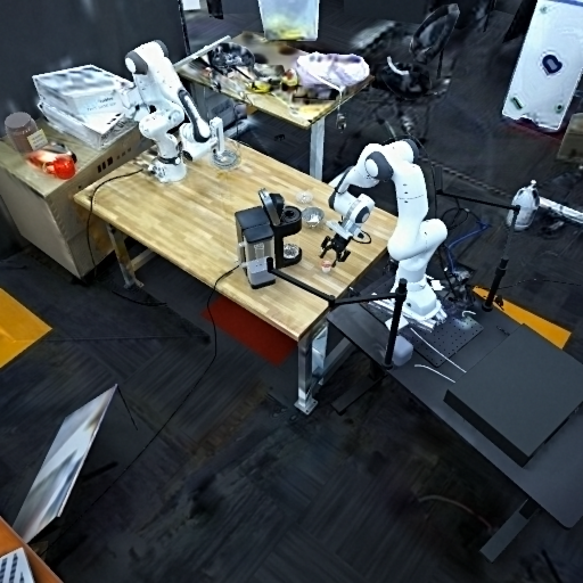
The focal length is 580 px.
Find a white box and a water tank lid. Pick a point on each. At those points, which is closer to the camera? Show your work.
White box: pixel (76, 97), depth ≈ 324.2 cm
Water tank lid: pixel (262, 229), depth ≈ 244.6 cm
Compare the depths: 244.6 < 324.2
Closer: water tank lid
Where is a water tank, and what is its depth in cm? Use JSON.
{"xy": [260, 251], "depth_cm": 246.1}
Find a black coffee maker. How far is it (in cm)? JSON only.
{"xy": [287, 219], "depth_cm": 254.8}
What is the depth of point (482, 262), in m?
3.743
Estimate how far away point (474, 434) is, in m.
2.132
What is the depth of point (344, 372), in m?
3.201
